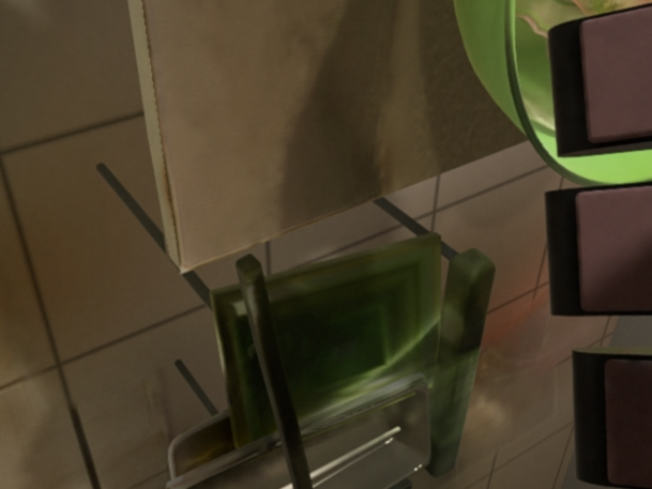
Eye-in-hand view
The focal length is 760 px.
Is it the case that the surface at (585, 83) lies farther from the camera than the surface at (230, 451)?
no
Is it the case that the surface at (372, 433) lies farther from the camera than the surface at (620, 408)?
yes
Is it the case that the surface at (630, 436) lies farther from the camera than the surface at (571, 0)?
no
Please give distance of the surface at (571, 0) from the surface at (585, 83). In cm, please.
34.0cm
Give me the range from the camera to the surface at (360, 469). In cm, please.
148.0cm
